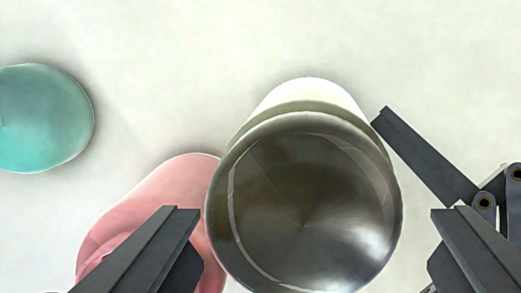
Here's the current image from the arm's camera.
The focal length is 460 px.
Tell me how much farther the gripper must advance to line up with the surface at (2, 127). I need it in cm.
12.6 centimetres

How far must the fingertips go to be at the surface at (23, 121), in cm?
21.7 centimetres

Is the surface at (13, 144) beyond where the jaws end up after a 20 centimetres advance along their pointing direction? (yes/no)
no

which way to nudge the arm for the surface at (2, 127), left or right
left

